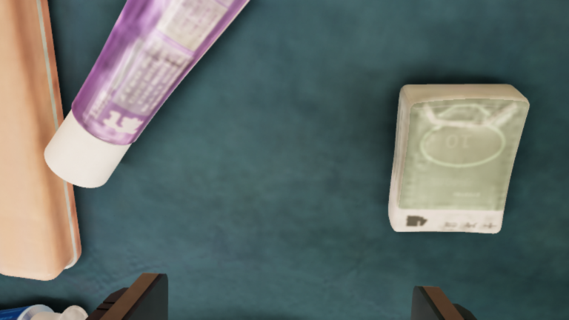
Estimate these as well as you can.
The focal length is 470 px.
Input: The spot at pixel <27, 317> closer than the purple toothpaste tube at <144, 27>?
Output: Nope
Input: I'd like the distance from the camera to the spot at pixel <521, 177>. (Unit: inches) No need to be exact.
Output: Close to 10 in.
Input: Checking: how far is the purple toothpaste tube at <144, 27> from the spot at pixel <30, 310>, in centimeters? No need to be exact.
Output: 22 cm
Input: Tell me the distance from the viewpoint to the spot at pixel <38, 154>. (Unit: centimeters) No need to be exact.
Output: Its depth is about 24 cm.
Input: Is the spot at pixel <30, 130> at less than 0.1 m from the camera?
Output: Nope
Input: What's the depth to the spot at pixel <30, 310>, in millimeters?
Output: It's roughly 307 mm from the lens.
